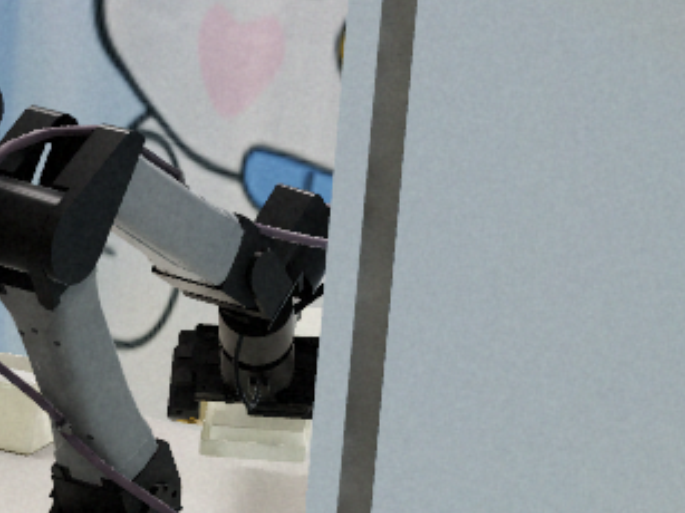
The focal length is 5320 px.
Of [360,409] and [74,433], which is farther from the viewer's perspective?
[74,433]

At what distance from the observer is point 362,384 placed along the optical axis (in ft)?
11.00

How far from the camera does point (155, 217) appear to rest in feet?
12.64

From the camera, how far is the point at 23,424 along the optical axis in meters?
4.39

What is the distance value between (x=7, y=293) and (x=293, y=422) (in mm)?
395

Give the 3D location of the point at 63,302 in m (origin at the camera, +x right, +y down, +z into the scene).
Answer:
(-0.198, 0.032, 3.770)

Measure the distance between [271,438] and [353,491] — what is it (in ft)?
2.39

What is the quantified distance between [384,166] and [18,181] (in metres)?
0.52

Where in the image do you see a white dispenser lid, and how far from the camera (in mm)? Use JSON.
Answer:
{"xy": [219, 429], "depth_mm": 4096}

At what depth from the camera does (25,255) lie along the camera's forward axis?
3.74 m

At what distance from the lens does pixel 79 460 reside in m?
3.88

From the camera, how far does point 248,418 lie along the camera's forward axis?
411.7 centimetres

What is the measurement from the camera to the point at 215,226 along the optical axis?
12.837 feet

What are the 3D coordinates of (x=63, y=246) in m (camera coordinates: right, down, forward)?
(-0.196, -0.007, 3.731)

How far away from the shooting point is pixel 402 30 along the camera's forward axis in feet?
10.80

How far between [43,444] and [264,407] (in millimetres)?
374

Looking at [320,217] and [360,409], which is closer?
[360,409]
